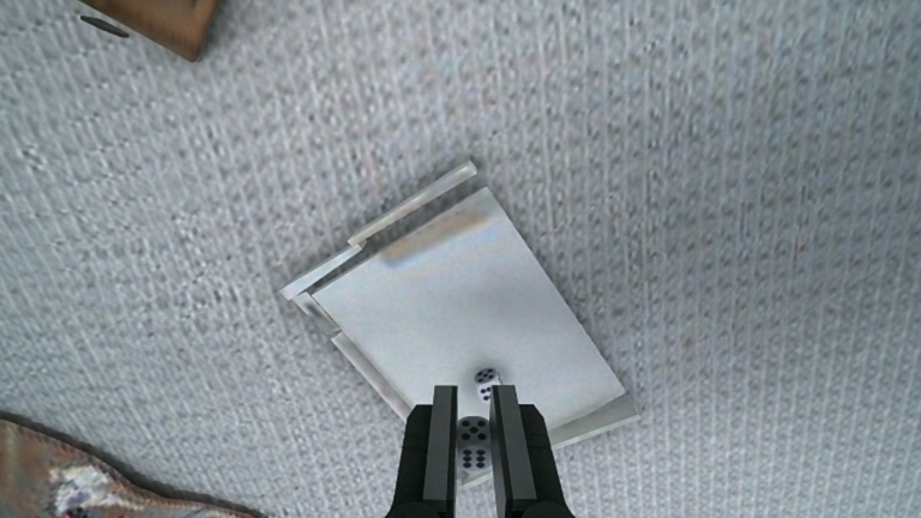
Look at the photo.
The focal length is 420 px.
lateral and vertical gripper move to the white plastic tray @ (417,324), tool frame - 2.4 cm left, 1.5 cm down
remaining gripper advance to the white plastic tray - 7.2 cm
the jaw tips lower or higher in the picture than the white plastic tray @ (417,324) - lower
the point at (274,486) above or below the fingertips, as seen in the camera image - below
